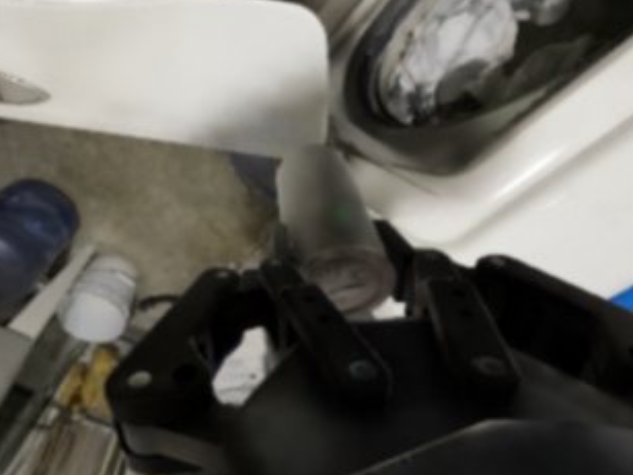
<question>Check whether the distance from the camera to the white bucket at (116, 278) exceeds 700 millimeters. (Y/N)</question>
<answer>Y</answer>
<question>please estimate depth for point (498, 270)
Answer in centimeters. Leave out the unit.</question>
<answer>12.7</answer>
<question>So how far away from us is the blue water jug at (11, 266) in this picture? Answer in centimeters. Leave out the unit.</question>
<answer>84.1</answer>
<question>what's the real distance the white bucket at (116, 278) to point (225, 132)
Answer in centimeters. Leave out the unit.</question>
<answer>114.3</answer>
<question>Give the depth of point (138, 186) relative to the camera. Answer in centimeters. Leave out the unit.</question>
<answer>118.1</answer>
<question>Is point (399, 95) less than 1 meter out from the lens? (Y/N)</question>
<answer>Y</answer>
